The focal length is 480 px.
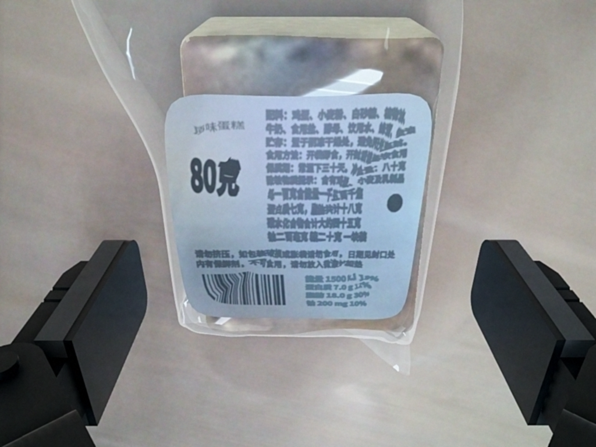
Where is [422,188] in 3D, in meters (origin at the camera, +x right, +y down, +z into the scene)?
(0.032, -0.009, 0.123)

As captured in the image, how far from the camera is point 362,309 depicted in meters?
0.143

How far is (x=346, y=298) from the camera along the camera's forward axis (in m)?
0.140

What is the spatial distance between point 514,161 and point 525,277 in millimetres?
87

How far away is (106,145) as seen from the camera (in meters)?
0.171

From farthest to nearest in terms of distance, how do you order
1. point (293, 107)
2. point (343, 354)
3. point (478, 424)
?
point (478, 424) → point (343, 354) → point (293, 107)

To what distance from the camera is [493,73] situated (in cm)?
15.8

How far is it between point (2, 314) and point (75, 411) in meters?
0.176

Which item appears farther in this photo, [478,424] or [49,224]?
[478,424]

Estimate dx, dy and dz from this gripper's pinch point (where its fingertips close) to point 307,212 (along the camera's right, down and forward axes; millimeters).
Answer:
(0, -12, 0)

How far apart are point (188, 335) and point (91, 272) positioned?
0.120 meters

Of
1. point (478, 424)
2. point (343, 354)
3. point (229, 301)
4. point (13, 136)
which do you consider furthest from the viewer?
point (478, 424)

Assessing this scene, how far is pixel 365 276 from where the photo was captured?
136 mm

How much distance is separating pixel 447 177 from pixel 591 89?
0.176 ft

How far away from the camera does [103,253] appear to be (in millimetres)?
108

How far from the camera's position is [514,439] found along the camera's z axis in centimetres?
24.9

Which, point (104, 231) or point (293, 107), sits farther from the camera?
point (104, 231)

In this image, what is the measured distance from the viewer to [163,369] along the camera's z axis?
0.225 metres

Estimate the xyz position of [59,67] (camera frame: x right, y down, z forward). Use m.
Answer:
(-0.078, -0.051, 0.158)

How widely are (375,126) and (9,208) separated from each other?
0.479ft

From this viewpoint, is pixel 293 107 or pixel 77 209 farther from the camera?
pixel 77 209

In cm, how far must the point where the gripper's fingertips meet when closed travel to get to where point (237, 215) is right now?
2.2

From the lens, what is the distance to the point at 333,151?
0.118 metres

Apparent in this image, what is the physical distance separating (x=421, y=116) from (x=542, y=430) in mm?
208

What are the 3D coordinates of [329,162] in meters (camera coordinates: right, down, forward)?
(0.008, -0.015, 0.119)

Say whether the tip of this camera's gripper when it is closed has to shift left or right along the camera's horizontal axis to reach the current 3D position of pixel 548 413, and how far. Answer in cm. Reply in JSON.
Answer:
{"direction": "right", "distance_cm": 4.3}

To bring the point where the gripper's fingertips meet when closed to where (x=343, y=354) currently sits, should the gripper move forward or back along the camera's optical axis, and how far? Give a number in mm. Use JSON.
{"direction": "forward", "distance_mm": 94}
